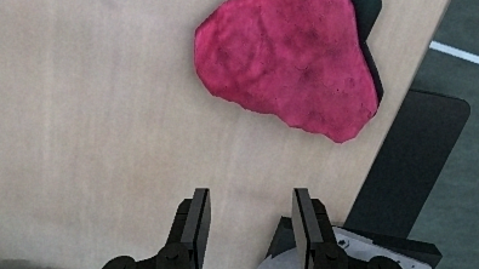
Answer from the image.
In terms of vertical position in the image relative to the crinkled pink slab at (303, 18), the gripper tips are further down.
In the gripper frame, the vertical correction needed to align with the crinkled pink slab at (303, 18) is 77 mm up.
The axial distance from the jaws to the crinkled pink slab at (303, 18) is 136 mm.
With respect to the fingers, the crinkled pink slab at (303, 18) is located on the right.
